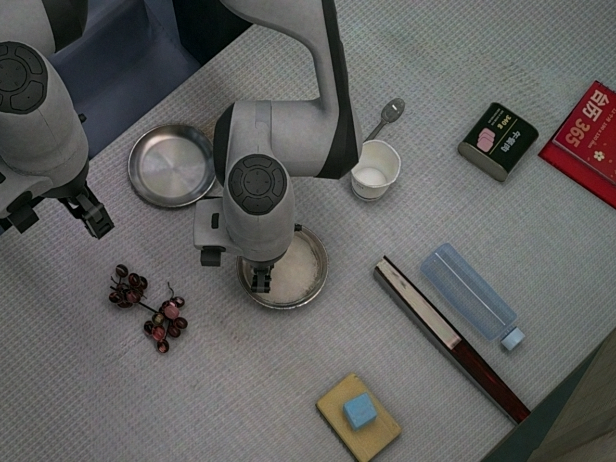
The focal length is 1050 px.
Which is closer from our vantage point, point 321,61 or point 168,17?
point 321,61

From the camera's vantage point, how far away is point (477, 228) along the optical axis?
5.242ft

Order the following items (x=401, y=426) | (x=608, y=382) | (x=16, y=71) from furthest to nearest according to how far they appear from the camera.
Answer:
(x=608, y=382)
(x=401, y=426)
(x=16, y=71)

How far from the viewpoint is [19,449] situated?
147.9cm

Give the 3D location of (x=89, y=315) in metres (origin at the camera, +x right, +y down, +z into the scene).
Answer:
(-0.323, 0.125, 1.543)

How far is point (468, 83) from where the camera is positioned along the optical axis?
5.504ft

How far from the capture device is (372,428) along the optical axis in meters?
1.468

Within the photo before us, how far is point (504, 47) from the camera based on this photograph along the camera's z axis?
1.699 m

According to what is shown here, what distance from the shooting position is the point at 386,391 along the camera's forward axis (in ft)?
4.968

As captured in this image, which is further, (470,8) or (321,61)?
(470,8)

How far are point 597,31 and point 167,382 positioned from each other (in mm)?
893

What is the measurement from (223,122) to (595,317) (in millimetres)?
652

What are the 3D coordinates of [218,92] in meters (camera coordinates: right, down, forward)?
(-0.143, -0.220, 1.665)

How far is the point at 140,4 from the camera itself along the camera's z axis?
1.722 metres

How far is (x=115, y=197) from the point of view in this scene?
1.604 m

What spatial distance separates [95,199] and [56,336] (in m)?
0.395

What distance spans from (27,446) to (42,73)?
700 millimetres

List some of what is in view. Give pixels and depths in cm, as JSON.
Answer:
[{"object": "spoon", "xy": [394, 107], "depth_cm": 165.9}, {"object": "steel plate", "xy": [175, 172], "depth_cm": 161.9}, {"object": "clear blue plastic bottle", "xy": [454, 283], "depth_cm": 151.2}, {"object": "dark green tin can", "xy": [499, 134], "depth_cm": 159.3}]
